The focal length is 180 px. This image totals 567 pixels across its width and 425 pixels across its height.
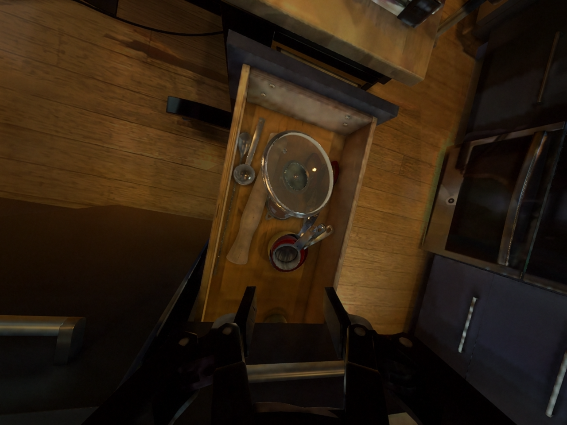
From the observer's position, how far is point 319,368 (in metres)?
0.20

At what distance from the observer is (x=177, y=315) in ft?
1.00

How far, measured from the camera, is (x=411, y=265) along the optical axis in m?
1.35

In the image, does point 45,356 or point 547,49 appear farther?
point 547,49

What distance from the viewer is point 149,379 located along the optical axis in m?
0.07

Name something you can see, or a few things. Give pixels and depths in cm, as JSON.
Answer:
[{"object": "oven door", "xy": [494, 188], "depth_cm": 96.6}, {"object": "spoon", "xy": [243, 139], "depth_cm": 36.9}, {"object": "glass pot lid", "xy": [296, 181], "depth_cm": 36.9}, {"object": "measuring cup", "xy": [288, 254], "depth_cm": 39.8}, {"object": "steel scoop", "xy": [242, 173], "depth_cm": 38.1}, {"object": "wooden roller", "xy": [236, 256], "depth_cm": 35.7}]

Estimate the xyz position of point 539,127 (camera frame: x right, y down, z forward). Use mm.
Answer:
(1228, -407, 850)

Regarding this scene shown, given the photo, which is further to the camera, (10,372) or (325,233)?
(325,233)

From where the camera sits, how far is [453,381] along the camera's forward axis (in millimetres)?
65

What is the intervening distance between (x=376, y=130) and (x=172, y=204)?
4.194ft

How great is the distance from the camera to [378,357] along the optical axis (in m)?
0.08

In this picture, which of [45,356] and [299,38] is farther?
[299,38]

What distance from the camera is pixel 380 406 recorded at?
54mm

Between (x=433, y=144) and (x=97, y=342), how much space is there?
1766 millimetres

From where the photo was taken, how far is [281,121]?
1.284ft

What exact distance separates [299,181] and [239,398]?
0.34 meters

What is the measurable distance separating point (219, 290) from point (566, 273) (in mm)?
1343

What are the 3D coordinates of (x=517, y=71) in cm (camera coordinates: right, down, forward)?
(131.7, -79.3, 99.9)
